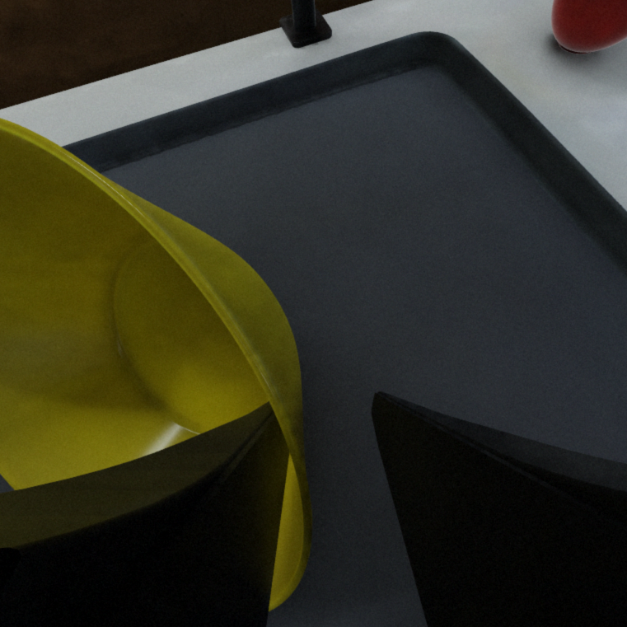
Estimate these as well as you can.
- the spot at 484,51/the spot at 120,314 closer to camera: the spot at 120,314
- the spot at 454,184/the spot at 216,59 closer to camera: the spot at 454,184
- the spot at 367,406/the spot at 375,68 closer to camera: the spot at 367,406
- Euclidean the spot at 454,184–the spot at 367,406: 19cm
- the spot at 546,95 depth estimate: 25cm
